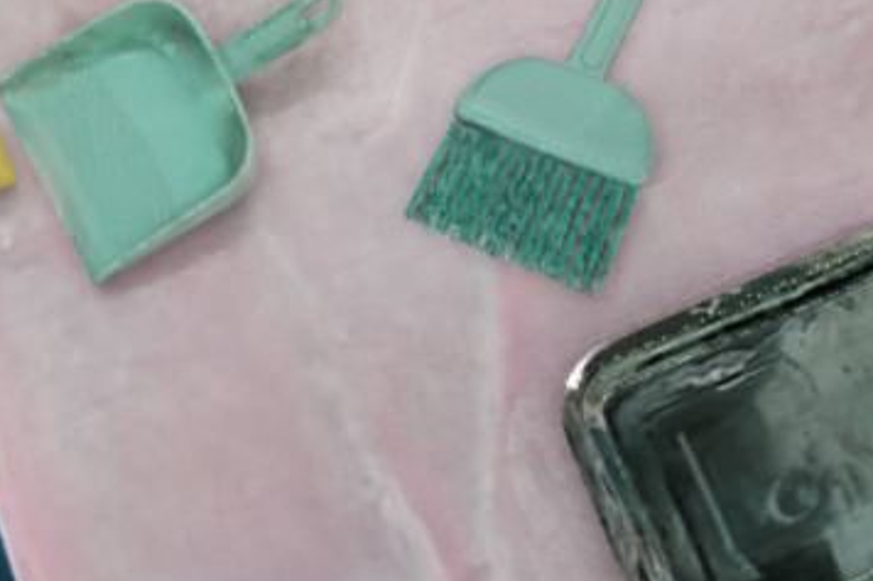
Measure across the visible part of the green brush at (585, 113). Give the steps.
Physical span ≈ 10.7 cm
Opposite edges: (487, 71), (654, 144)
Span in the image = √((654 - 487)² + (144 - 71)²) = 182 px
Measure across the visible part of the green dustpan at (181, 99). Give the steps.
Physical span ≈ 20.8 cm
Opposite edges: (41, 183), (343, 4)
Span in the image = √((343 - 41)² + (183 - 4)²) = 351 px
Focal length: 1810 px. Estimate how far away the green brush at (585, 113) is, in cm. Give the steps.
Depth = focal length · physical span / span in the image = 1810 · 10.7 / 182 = 106.4 cm
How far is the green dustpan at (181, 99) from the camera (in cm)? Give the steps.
Depth = focal length · physical span / span in the image = 1810 · 20.8 / 351 = 107.3 cm
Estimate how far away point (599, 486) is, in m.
0.957
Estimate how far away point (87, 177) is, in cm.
105.7
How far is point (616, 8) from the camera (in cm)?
104.8
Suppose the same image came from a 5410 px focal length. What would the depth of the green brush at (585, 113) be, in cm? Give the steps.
Depth = focal length · physical span / span in the image = 5410 · 10.7 / 182 = 318.1 cm
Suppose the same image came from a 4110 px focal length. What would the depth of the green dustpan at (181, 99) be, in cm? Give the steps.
Depth = focal length · physical span / span in the image = 4110 · 20.8 / 351 = 243.6 cm
